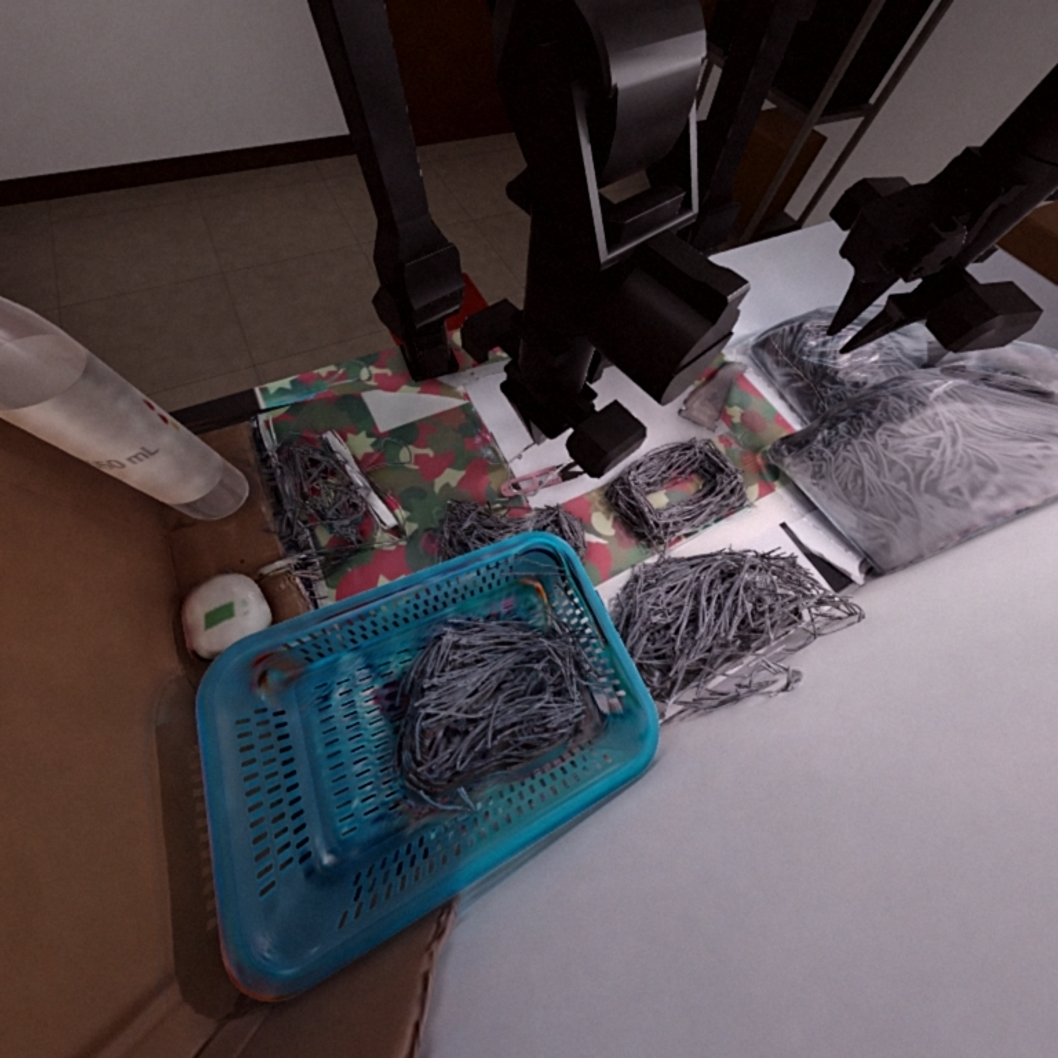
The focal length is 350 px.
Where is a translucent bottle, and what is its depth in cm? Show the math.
Pixel: (116, 434)
Opposite edges: (84, 460), (131, 384)
Size in the image = sqrt((131 - 84)^2 + (460 - 384)^2) = 89 px
Real size ≈ 6.4 cm
Distance from the camera = focal length * real size / size in the image = 350 * 6.4 / 89 = 25.2 cm
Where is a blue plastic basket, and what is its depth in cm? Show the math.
Pixel: (298, 909)
Opposite edges: (319, 607), (466, 887)
Size in the image = sqrt((466 - 319)^2 + (887 - 607)^2) = 316 px
Real size ≈ 20.9 cm
Distance from the camera = focal length * real size / size in the image = 350 * 20.9 / 316 = 23.1 cm
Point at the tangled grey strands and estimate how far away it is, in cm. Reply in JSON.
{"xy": [298, 448], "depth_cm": 40.7}
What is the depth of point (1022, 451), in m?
0.331
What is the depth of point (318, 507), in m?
0.382
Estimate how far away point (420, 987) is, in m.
0.161
